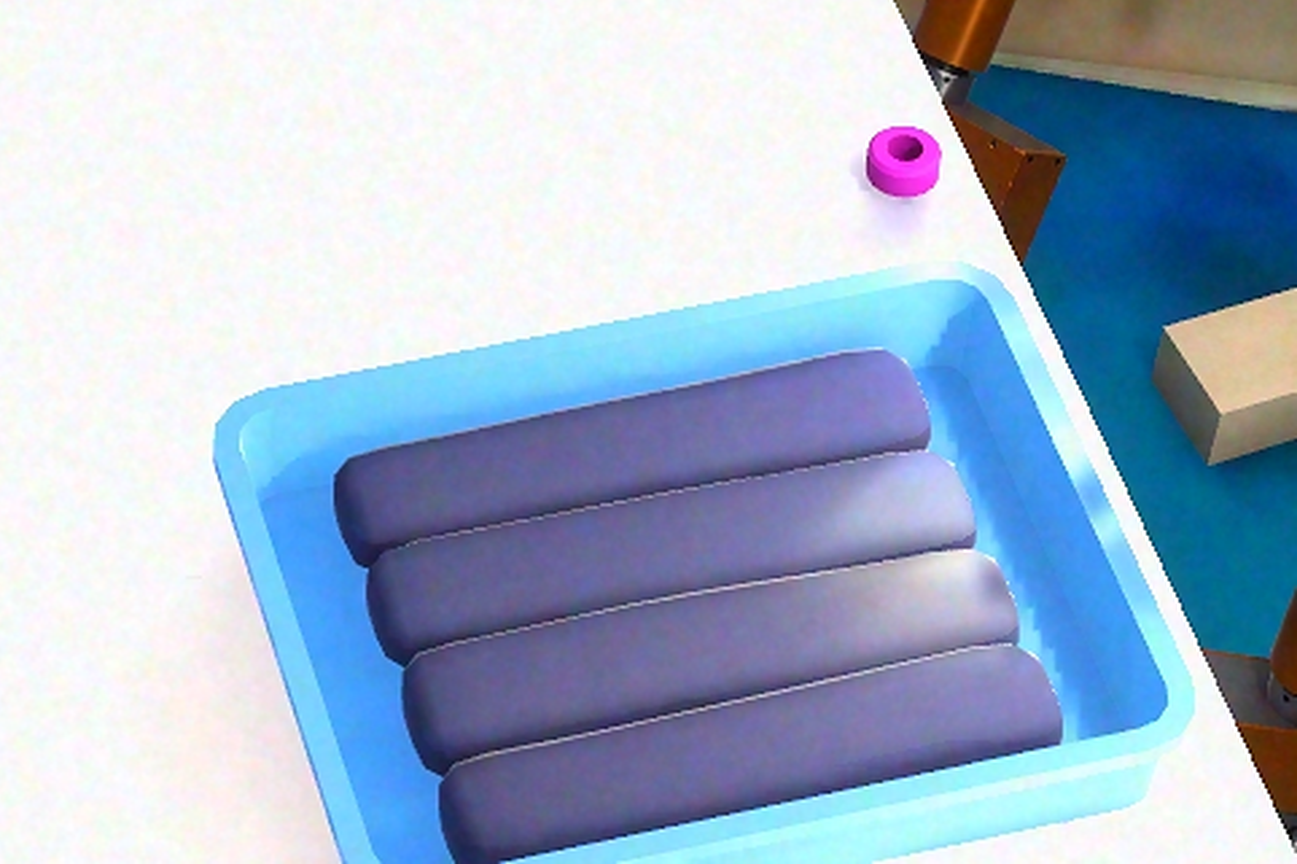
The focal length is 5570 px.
<question>Is the pink ring at column 900, row 173 small enough across to fit a 0.2 feet opening? Reply YES or NO.</question>
<answer>YES</answer>
<question>The pink ring at column 900, row 173 — depth in feet?</question>
<answer>The pink ring at column 900, row 173 sits about 7.8 feet away.</answer>
